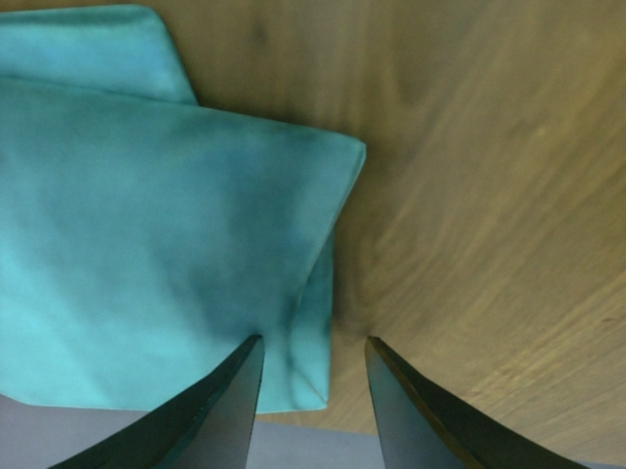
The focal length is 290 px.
Report the depth value at the spot at (240, 442).
8.6 cm
Report the depth value at the spot at (606, 26).
5.6 cm
Report the depth value at the spot at (469, 140).
7.2 cm
Report the depth value at the spot at (419, 444).
6.4 cm
